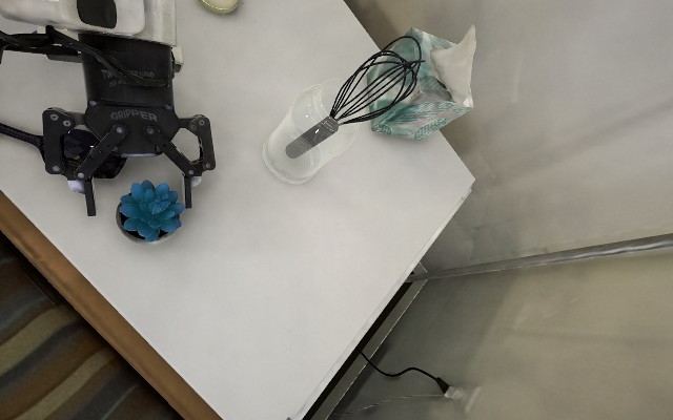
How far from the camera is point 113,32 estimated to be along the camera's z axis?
27.1cm

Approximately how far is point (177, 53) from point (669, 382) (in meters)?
0.861

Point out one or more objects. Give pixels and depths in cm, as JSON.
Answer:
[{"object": "blue succulent", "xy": [156, 217], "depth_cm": 36.2}, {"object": "black whisk", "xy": [399, 63], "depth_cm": 28.6}, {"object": "floor lamp", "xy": [659, 242], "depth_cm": 41.3}]

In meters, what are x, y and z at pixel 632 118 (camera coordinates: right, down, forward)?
(0.551, -0.171, 0.641)

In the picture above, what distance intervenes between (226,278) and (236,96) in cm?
26.2

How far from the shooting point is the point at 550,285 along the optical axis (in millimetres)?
898

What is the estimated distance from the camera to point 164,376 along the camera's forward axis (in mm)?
412

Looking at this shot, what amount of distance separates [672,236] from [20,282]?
2.463ft

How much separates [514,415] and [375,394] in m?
0.422

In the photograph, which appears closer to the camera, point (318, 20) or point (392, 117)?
point (392, 117)

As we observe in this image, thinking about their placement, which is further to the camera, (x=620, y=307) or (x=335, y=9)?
(x=620, y=307)

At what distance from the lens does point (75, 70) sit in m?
0.412

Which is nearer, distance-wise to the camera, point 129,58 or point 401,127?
point 129,58

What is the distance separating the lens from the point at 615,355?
2.097ft

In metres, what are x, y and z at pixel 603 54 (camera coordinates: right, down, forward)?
(0.474, -0.278, 0.613)

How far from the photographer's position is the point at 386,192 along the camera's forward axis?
23.20 inches

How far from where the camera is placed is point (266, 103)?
20.56 inches

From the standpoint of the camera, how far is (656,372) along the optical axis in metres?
0.573
